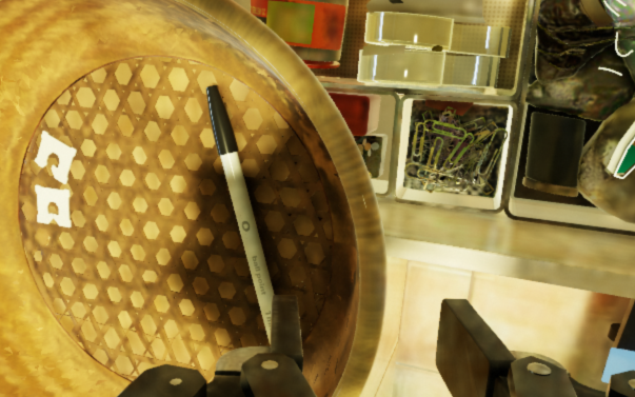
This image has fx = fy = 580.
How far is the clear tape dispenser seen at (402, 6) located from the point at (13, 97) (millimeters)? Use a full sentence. The estimated distance from the point at (13, 97) to the clear tape dispenser seen at (402, 6) is 234 millimeters.
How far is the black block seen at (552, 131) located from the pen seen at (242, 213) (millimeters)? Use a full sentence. The estimated distance from the pen seen at (242, 213) to the black block seen at (552, 131) is 224 millimeters.
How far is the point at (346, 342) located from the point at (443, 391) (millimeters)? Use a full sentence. The estimated distance from the point at (443, 391) to the point at (346, 342) is 1121 millimeters.
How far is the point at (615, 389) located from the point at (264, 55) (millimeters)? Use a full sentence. The estimated distance from the point at (264, 55) to the point at (615, 389) is 146 millimeters.
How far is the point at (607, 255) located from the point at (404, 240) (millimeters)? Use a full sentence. The estimated distance from the point at (404, 240) to the point at (607, 255) is 113 millimeters.
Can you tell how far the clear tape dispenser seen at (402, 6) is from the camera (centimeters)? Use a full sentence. The distance between the lens and the clear tape dispenser seen at (402, 6) is 37.2 centimeters.
